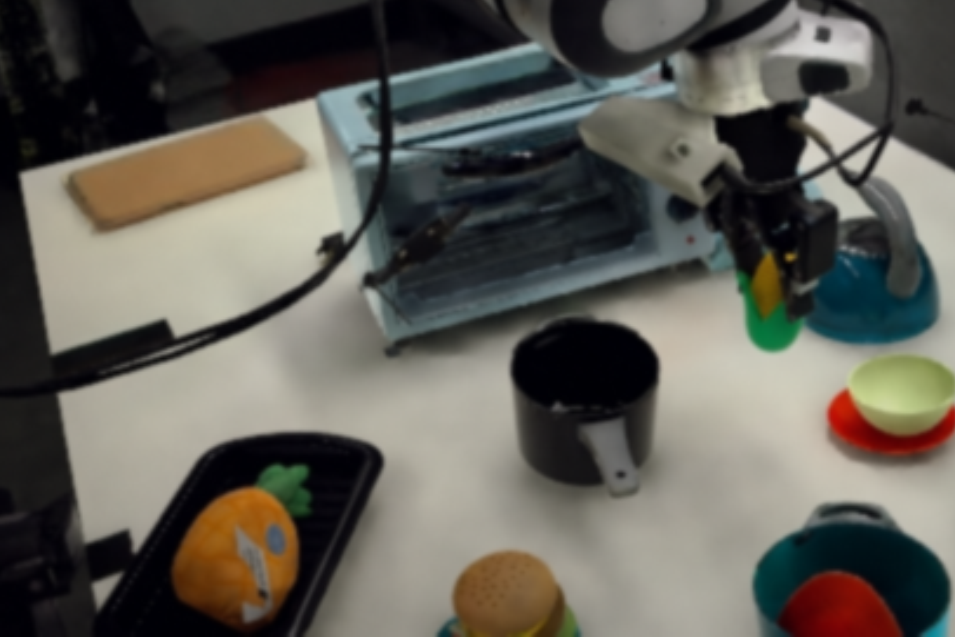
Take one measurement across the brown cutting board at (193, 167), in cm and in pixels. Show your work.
True span ≈ 26.6 cm
Edge pixels: (77, 205), (291, 137)
Span in the image = √((291 - 77)² + (205 - 137)²) = 225 px
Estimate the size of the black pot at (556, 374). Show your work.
True span ≈ 13.7 cm
Edge pixels: (576, 486), (589, 315)
Span in the image = √((589 - 576)² + (486 - 315)²) = 171 px
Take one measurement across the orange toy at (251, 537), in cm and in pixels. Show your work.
True span ≈ 7.7 cm
Edge pixels: (200, 512), (298, 561)
Span in the image = √((298 - 200)² + (561 - 512)²) = 110 px
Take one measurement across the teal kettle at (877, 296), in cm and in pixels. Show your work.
True span ≈ 11.8 cm
Edge pixels: (859, 343), (910, 215)
Span in the image = √((910 - 859)² + (343 - 215)²) = 138 px
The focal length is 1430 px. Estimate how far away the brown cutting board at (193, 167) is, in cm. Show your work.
Depth = focal length · true span / span in the image = 1430 · 26.6 / 225 = 169.1 cm
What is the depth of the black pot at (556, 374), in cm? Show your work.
Depth = focal length · true span / span in the image = 1430 · 13.7 / 171 = 114.6 cm
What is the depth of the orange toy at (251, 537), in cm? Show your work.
Depth = focal length · true span / span in the image = 1430 · 7.7 / 110 = 100.1 cm
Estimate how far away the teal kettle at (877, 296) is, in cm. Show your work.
Depth = focal length · true span / span in the image = 1430 · 11.8 / 138 = 122.3 cm
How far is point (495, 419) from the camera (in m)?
1.19
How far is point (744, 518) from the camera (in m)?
1.03
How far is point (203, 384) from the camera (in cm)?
129.1
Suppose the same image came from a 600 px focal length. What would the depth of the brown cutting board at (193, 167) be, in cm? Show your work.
Depth = focal length · true span / span in the image = 600 · 26.6 / 225 = 70.9 cm
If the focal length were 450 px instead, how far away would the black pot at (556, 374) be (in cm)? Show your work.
Depth = focal length · true span / span in the image = 450 · 13.7 / 171 = 36.1 cm
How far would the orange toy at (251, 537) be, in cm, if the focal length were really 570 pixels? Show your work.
Depth = focal length · true span / span in the image = 570 · 7.7 / 110 = 39.9 cm
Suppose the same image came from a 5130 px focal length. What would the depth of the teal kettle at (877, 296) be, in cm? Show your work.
Depth = focal length · true span / span in the image = 5130 · 11.8 / 138 = 438.7 cm
